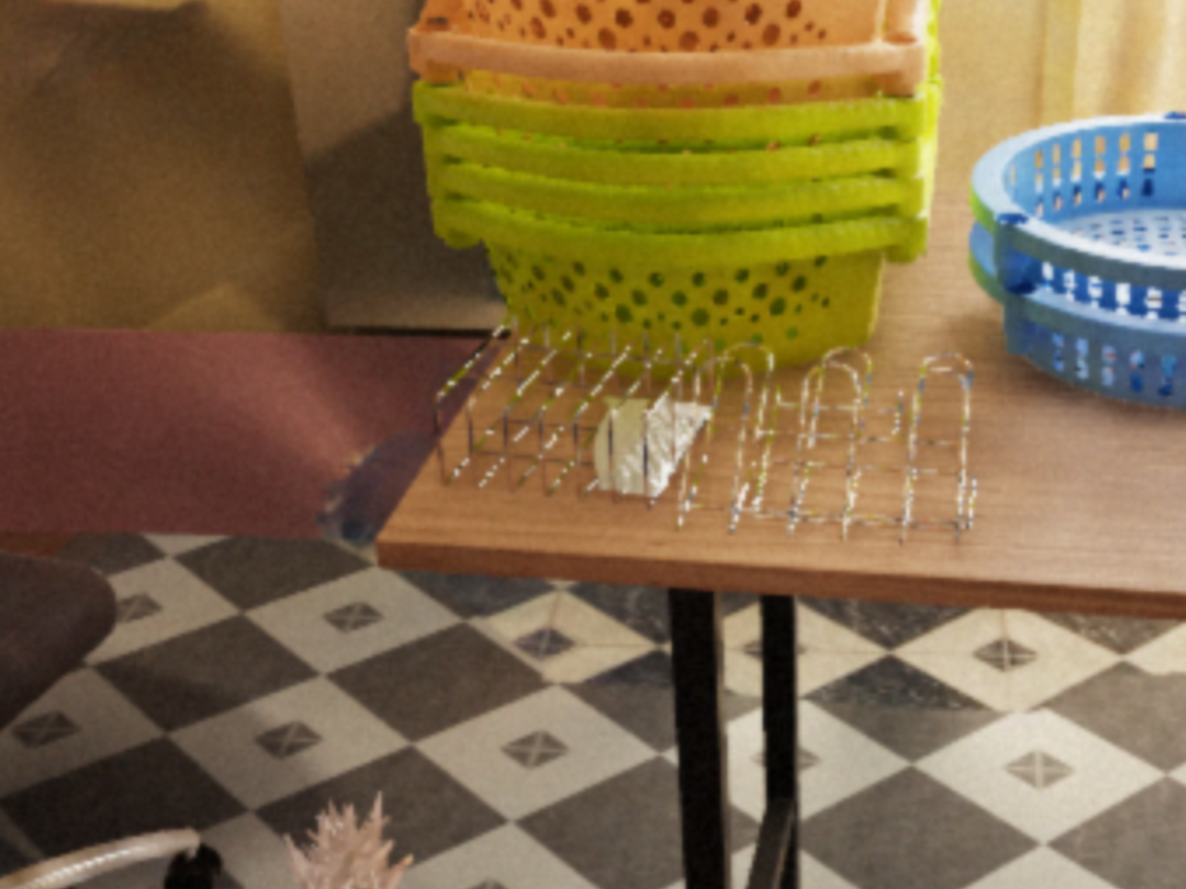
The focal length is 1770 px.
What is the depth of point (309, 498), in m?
2.326
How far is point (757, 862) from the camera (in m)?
1.592
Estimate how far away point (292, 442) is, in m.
2.283
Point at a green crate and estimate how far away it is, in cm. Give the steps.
Pixel: (606, 211)
Opposite edges: (430, 194), (923, 206)
Apparent size = sqrt((923 - 430)^2 + (206 - 194)^2) = 493 px
Physical size ≈ 31.1 cm
Distance = focal length * physical size / apparent size = 1770 * 31.1 / 493 = 111.7 cm
